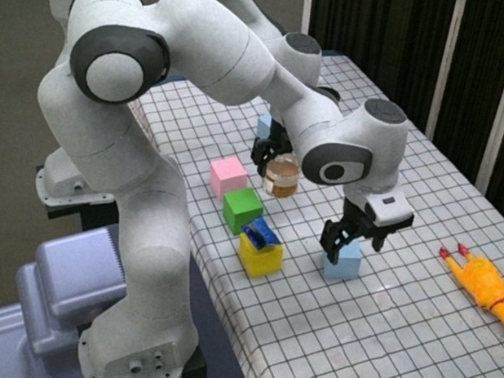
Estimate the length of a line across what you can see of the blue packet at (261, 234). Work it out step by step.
Actual span ~ 5.1 cm
Endpoints: (251, 242), (271, 228)
Span in the image = sqrt((271 - 251)**2 + (242 - 228)**2) = 24 px
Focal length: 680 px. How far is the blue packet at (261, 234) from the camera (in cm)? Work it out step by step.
Distance = focal length * actual span / span in the image = 680 * 5.1 / 24 = 144.5 cm
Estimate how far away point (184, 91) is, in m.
1.993
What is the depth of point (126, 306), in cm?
121.5
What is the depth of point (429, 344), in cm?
134.7
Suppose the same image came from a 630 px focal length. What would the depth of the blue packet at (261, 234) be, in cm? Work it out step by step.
Distance = focal length * actual span / span in the image = 630 * 5.1 / 24 = 133.9 cm
